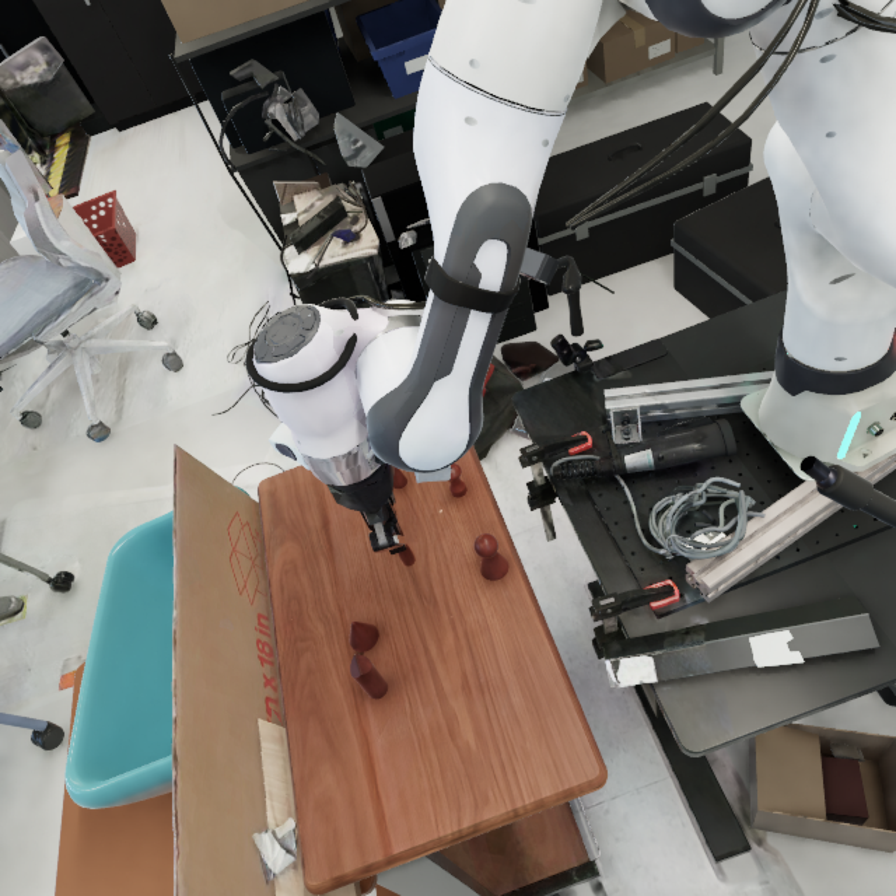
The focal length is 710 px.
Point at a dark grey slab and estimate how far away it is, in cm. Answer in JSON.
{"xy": [847, 630], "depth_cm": 78.4}
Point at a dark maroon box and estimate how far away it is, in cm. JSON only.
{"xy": [840, 795], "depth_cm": 124.6}
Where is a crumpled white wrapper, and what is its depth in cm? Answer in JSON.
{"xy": [269, 842], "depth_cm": 76.6}
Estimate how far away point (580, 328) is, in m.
1.092
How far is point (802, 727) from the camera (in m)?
1.295
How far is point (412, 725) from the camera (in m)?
0.841
